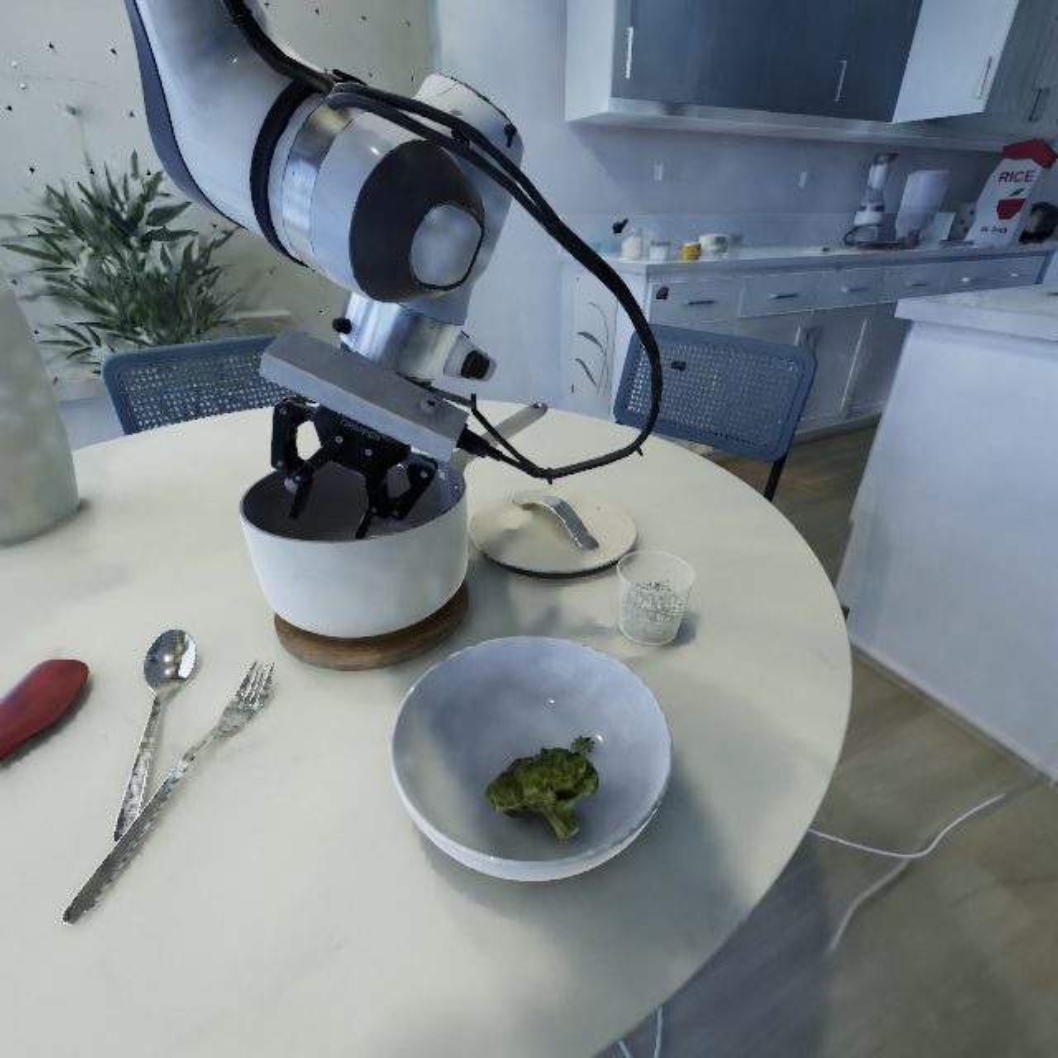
distance camera to the chair at (706,341) - 1364 mm
the clear cup at (648,627) width (real) - 60 mm
less depth (the clear cup at (648,627) vs the silver fork at (237,714)) - The silver fork
the silver spoon at (171,671) distance from lens - 474 mm
